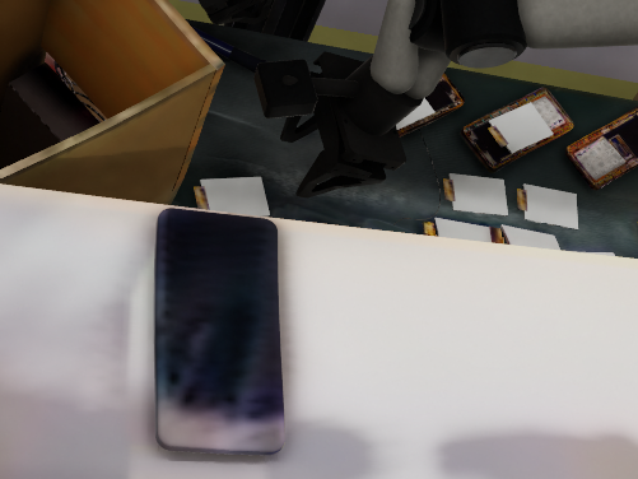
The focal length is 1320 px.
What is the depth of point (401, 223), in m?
1.249
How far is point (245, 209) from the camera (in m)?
1.195
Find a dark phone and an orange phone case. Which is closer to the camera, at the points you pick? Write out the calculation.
Dark phone: at (223, 319), depth: about 70.8 cm
Orange phone case: at (562, 124), depth: about 135.8 cm
Compare the depths: 70.8 < 135.8
Answer: dark phone
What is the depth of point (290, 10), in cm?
155.6
